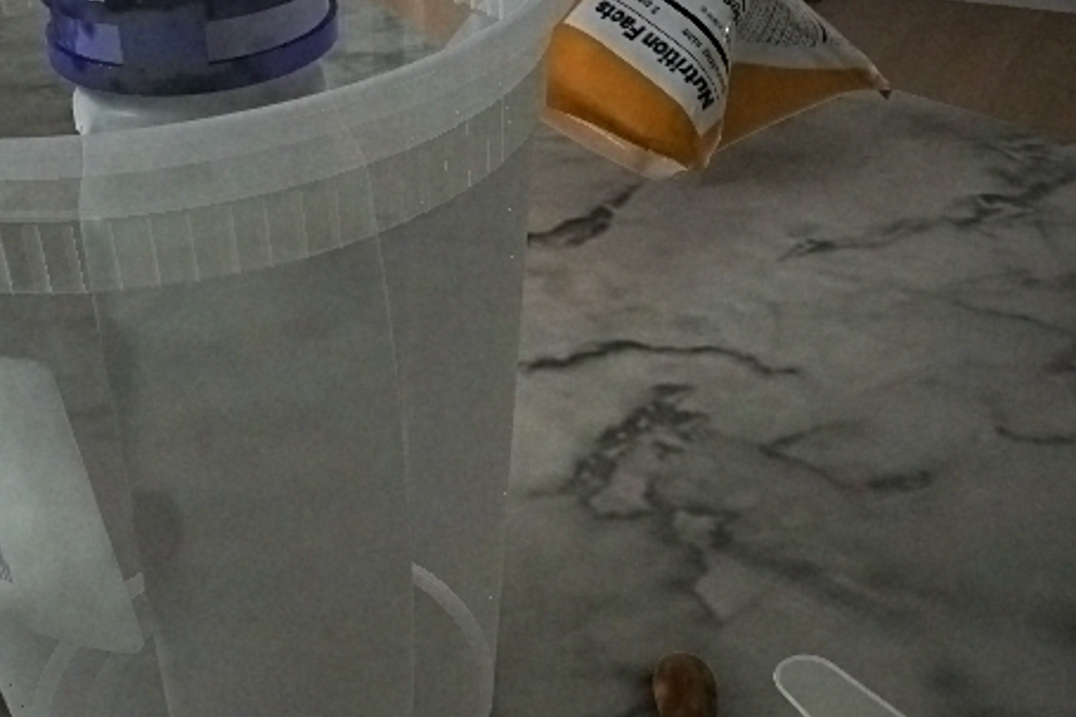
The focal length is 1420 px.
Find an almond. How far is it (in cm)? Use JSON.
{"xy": [698, 692], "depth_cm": 24.7}
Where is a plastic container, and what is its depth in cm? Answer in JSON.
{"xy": [256, 562], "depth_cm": 18.5}
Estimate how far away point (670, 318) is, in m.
0.363
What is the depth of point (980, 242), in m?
0.381
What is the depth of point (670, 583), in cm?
28.1
